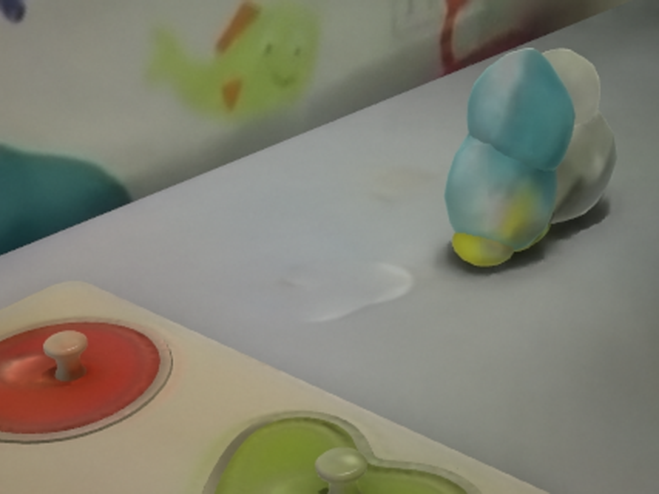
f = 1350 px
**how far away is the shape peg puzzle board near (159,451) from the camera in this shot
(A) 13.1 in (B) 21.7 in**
(A) 13.1 in

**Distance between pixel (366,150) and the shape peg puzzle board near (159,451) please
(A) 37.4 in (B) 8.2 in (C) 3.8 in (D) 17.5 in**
(B) 8.2 in

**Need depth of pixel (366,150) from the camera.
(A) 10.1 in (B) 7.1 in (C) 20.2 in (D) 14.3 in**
(C) 20.2 in

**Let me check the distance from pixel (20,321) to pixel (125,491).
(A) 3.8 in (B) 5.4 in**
(A) 3.8 in

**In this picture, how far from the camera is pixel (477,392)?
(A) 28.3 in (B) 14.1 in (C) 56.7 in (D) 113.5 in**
(B) 14.1 in

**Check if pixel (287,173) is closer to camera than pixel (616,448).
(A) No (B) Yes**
(A) No

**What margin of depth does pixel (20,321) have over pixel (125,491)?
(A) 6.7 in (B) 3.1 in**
(B) 3.1 in

